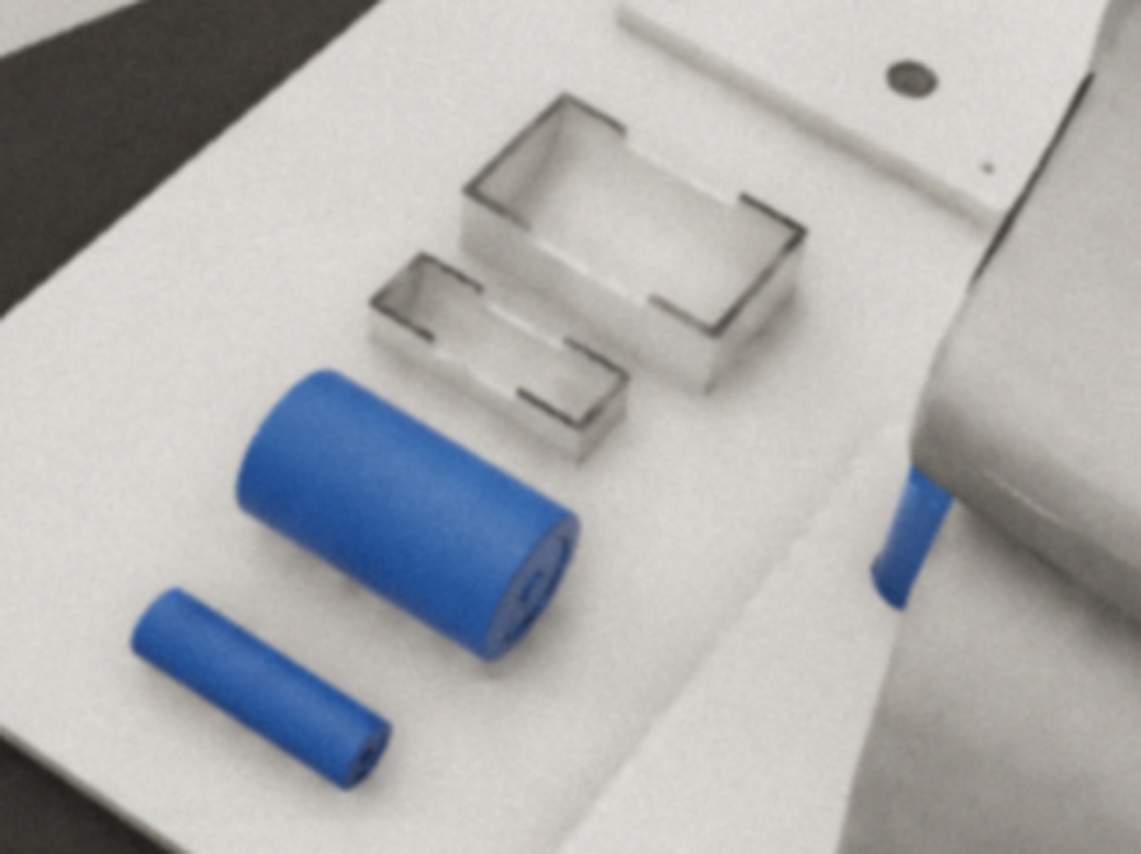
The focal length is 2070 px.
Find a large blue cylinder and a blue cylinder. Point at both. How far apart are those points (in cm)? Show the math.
Large blue cylinder: at (355, 474), depth ~ 38.6 cm
Blue cylinder: at (334, 722), depth ~ 37.4 cm
Gap across the image ~ 4.5 cm
Depth gap = 38.6 - 37.4 = 1.2 cm
Total distance = sqrt(gap across the image**2 + depth gap**2) = sqrt(4.5**2 + 1.2**2) = 4.7 cm
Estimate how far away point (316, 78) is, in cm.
48.6
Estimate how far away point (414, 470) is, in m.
0.387
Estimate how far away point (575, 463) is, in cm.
43.2
